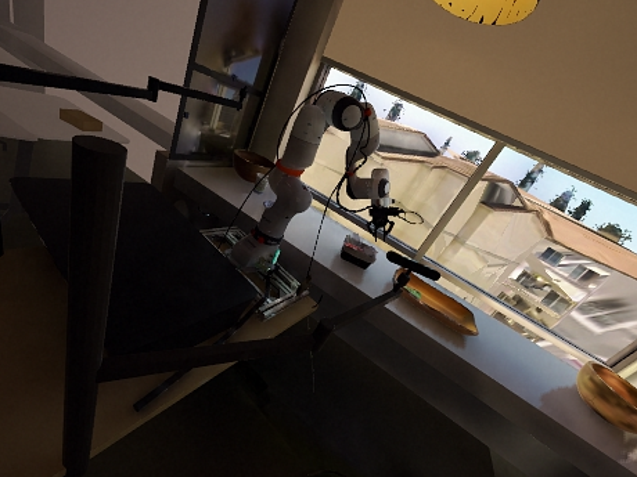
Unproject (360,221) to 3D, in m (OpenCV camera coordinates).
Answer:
(0.311, -0.125, 1.930)

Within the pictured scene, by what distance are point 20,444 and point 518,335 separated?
202.7 centimetres

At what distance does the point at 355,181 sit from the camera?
116.0 cm

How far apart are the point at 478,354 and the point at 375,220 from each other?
75.1 centimetres

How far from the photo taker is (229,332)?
78.4 cm

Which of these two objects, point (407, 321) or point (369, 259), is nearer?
point (407, 321)

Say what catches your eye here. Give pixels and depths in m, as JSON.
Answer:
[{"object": "wooden tray", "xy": [432, 300], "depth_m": 1.422}, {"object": "wooden bowl", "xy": [611, 396], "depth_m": 1.122}, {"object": "flat brown slab", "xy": [86, 120], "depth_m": 1.427}]

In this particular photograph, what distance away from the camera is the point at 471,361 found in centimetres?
111.2

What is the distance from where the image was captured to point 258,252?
1.019m

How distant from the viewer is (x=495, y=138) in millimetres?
1510

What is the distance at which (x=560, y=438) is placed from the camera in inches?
40.49

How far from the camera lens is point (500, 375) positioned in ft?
3.670

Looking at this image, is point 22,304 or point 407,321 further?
point 407,321

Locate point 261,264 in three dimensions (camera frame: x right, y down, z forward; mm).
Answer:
(-226, 102, 1029)

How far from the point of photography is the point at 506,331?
152.8cm

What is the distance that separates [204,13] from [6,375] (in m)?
1.487

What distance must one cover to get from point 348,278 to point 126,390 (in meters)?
0.898

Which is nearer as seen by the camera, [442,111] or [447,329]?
[447,329]
